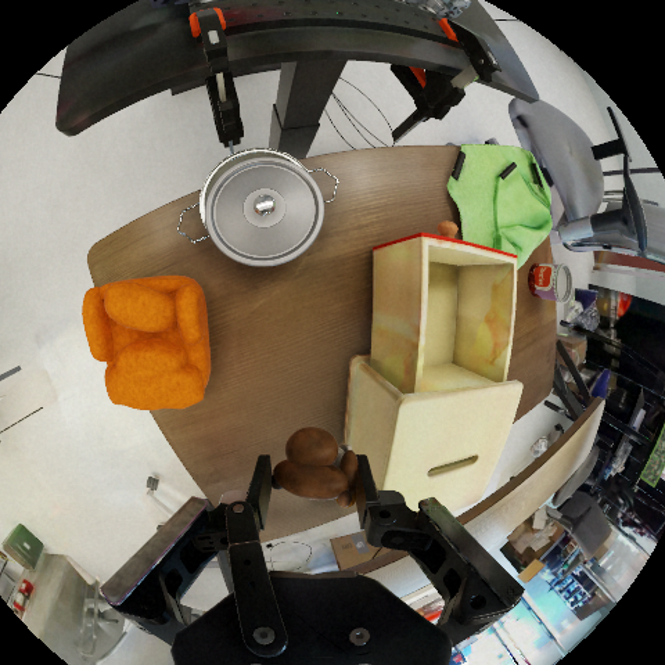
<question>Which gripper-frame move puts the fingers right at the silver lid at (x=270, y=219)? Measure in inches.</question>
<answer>left: 1.3 inches / up: 5.9 inches / forward: 3.8 inches</answer>
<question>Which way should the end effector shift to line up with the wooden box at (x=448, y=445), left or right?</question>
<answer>right</answer>
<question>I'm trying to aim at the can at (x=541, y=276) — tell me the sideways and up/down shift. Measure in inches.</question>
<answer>right: 13.0 inches / up: 5.2 inches</answer>
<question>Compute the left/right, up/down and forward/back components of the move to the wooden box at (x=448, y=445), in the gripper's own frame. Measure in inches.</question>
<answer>right: 4.5 inches / down: 1.1 inches / forward: 2.0 inches</answer>
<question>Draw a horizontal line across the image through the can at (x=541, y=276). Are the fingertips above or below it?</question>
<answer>below</answer>
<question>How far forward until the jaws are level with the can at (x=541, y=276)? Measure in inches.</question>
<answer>7.0 inches</answer>
